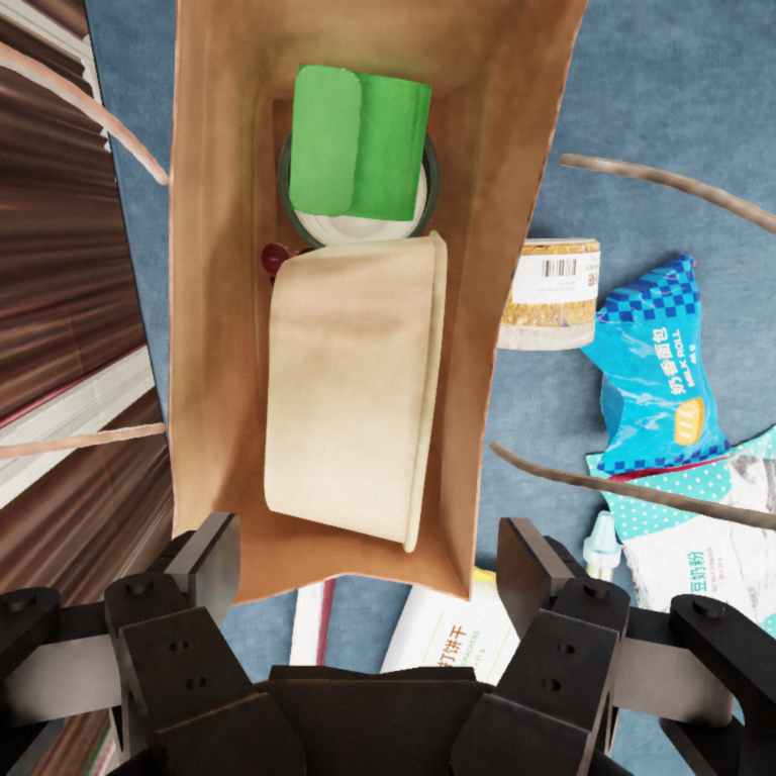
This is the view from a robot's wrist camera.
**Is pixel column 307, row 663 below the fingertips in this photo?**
yes

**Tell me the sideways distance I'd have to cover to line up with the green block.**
0.1 centimetres to the left

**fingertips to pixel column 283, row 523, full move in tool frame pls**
3.8 centimetres to the left, 2.8 centimetres down, 8.8 centimetres forward

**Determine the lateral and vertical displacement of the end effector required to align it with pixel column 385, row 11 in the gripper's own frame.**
0.7 centimetres to the right, 17.5 centimetres up

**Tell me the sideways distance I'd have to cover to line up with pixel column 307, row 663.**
5.5 centimetres to the left

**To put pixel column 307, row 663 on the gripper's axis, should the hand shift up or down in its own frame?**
down

